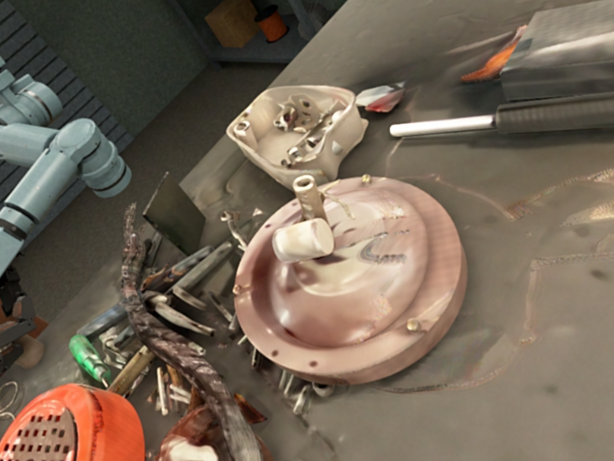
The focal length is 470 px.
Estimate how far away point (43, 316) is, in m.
2.232
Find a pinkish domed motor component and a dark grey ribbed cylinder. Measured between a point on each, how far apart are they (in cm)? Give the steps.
Pinkish domed motor component: pixel (359, 265), depth ≈ 36.2 cm
Dark grey ribbed cylinder: pixel (602, 116), depth ≈ 38.0 cm
Gap across the image ≈ 23.5 cm
Depth gap = 38.0 - 36.2 = 1.8 cm
Straight-line distance = √(gap across the image² + depth gap²) = √(23.5² + 1.8²) = 23.6 cm
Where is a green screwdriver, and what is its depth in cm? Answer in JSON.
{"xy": [79, 350], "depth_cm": 52.6}
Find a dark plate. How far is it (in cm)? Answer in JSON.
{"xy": [176, 218], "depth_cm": 56.1}
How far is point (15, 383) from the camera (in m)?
0.579
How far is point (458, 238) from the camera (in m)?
0.367
